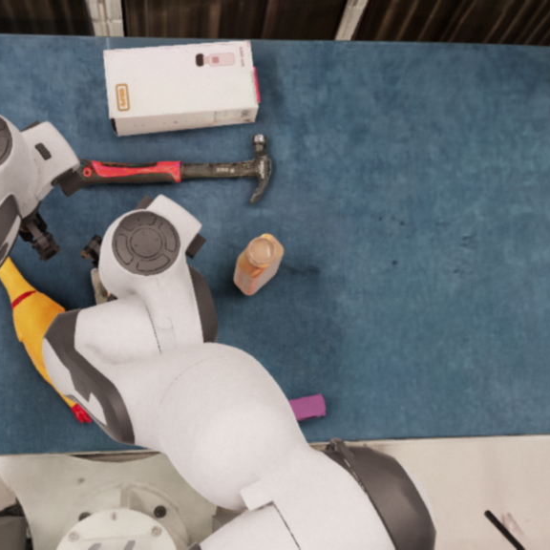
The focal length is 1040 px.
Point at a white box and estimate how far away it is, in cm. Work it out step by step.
Pixel: (132, 83)
Endpoints: (107, 93), (257, 79)
Apparent span = √((257 - 107)² + (93 - 79)²) = 151 px
Real span ≈ 21.0 cm
Depth = focal length · real span / apparent span = 1040 · 21.0 / 151 = 144.6 cm
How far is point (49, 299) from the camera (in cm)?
141.9
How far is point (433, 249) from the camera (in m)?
1.563
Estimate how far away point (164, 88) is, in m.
1.450
